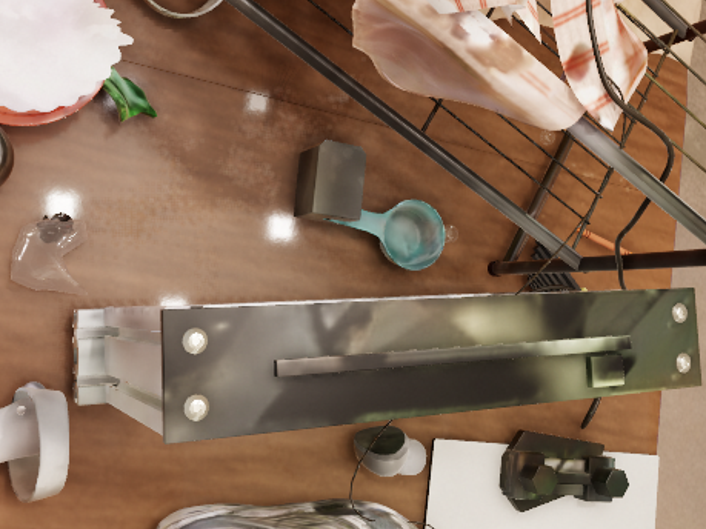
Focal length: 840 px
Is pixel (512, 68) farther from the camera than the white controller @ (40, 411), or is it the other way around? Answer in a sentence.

The white controller @ (40, 411) is more distant.

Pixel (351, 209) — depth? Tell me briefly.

About 0.790 meters from the camera.

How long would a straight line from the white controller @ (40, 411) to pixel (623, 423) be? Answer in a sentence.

I get 0.647 meters.

